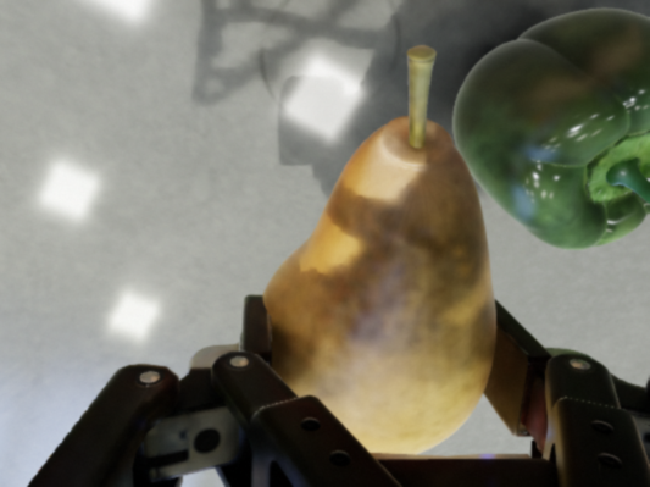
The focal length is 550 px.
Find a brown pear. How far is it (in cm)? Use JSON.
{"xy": [373, 292], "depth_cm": 11.2}
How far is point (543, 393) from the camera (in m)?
0.12
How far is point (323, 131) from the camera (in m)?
0.26
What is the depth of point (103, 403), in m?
0.10
